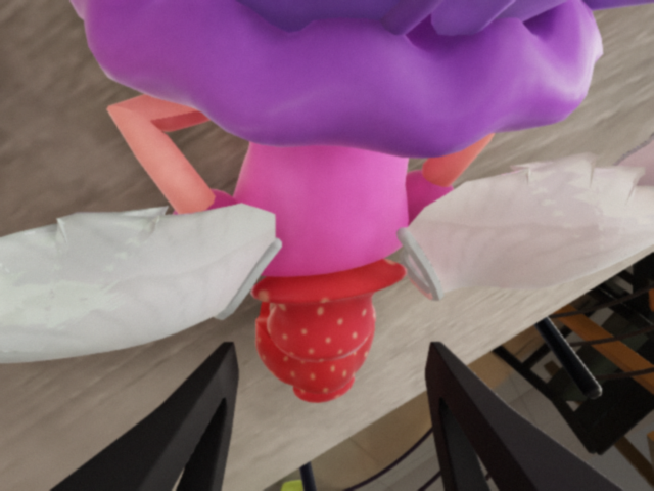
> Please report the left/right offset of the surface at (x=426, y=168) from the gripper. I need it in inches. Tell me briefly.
Taken left-right from the claw, the surface at (x=426, y=168) is located 0.8 in right.
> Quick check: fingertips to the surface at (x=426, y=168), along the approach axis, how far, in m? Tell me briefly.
The approach-axis offset between the TCP and the surface at (x=426, y=168) is 0.006 m.
